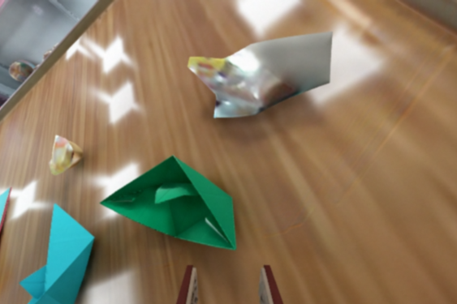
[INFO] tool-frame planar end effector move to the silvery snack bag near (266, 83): right: 4 cm; up: 12 cm
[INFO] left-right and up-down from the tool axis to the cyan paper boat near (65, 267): left: 22 cm; down: 11 cm
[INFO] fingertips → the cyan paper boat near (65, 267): 26 cm
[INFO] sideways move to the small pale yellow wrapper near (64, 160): left: 31 cm
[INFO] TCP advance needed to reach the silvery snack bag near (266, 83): 12 cm
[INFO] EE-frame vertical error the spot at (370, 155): up: 6 cm
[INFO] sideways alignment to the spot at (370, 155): right: 13 cm
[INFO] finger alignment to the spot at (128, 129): left: 18 cm; up: 6 cm
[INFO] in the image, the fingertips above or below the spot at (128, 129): below
